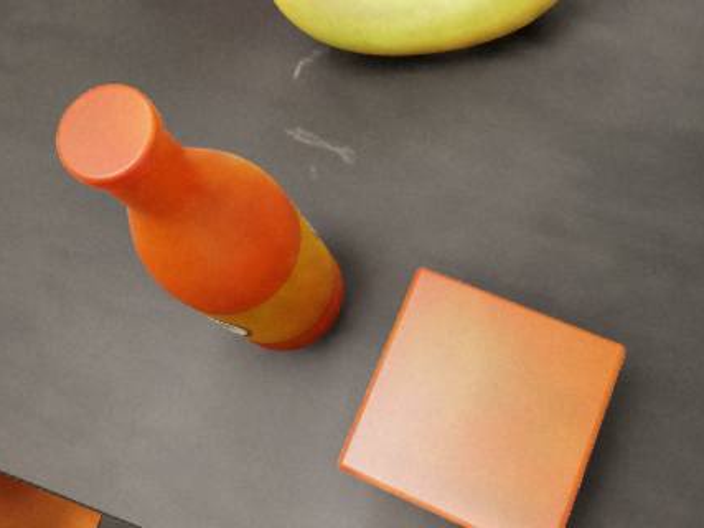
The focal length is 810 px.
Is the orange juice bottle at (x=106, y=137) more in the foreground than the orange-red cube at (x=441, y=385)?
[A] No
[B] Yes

B

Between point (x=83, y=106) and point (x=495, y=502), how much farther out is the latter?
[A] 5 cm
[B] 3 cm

B

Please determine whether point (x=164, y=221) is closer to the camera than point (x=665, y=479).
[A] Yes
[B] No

A

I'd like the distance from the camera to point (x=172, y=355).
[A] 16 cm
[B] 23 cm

B

